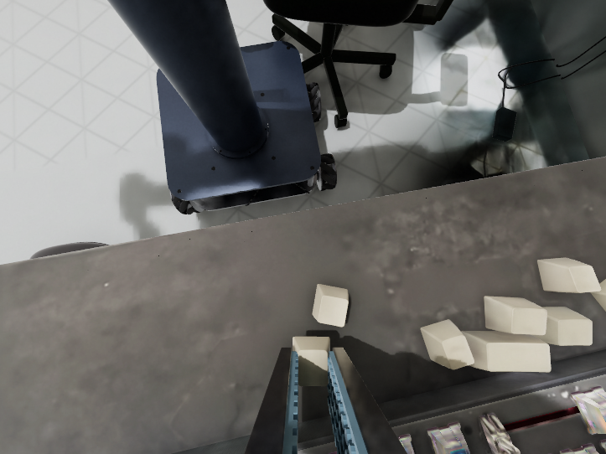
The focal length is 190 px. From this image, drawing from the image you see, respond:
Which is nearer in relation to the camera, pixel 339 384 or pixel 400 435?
pixel 339 384

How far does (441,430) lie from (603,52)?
5.254 ft

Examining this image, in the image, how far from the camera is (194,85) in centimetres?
34.0

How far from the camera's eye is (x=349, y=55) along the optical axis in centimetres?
84.2

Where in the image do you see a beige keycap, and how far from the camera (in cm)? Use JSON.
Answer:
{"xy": [576, 278], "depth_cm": 10.4}

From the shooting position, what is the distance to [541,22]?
983 mm

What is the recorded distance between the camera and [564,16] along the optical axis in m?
0.908

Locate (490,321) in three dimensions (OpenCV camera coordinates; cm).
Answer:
(10.7, 5.4, 10.9)

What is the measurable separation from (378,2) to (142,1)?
55.5cm

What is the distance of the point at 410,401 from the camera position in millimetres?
100

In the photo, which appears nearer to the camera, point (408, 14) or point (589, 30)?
point (408, 14)

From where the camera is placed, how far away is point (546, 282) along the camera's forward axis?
0.113 meters

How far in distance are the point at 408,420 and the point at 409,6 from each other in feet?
2.712

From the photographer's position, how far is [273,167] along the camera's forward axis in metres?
0.574

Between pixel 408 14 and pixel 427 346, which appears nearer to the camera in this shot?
pixel 427 346

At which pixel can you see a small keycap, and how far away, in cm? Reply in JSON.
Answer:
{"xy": [335, 313], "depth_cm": 9.9}

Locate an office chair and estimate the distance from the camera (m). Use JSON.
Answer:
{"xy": [398, 12], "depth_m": 0.513}

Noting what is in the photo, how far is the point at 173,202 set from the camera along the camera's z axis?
0.681 meters

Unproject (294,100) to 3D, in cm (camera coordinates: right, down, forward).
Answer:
(-3.3, -40.8, 60.5)

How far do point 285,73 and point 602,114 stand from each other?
1366 millimetres
